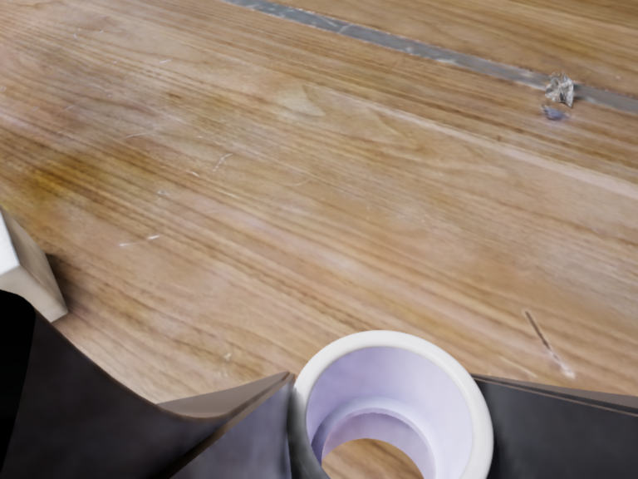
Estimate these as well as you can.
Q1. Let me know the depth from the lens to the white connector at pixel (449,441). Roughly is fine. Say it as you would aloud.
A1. Nine centimetres

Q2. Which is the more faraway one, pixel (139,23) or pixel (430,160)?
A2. Pixel (139,23)

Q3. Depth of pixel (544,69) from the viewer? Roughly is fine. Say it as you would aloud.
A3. Thirty-seven centimetres

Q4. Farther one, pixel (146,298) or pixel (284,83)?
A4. Pixel (284,83)

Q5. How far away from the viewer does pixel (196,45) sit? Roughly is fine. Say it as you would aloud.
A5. Forty-one centimetres

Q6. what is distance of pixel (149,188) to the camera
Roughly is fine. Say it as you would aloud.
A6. Thirty-two centimetres

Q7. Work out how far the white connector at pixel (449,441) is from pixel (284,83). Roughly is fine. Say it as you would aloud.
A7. Thirty-three centimetres

